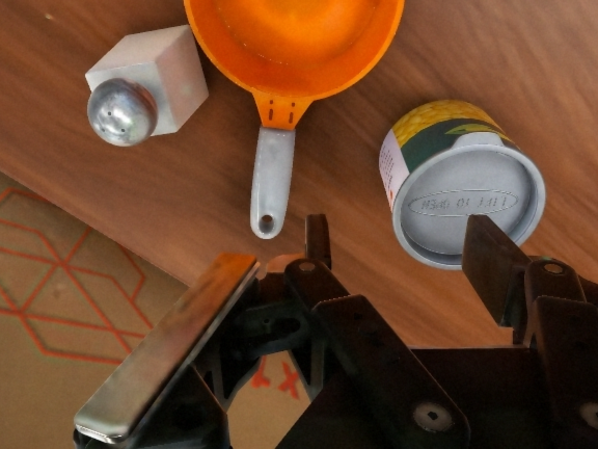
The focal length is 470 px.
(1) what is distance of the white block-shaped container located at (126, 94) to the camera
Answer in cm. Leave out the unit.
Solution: 16.6
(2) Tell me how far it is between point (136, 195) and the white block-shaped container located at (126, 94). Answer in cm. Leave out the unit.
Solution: 11.8
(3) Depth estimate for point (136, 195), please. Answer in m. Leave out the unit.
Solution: 0.274
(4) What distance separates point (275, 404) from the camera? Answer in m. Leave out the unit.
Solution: 0.343
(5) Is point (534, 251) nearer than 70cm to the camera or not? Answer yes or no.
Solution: Yes
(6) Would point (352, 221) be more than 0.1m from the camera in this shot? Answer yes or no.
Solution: Yes
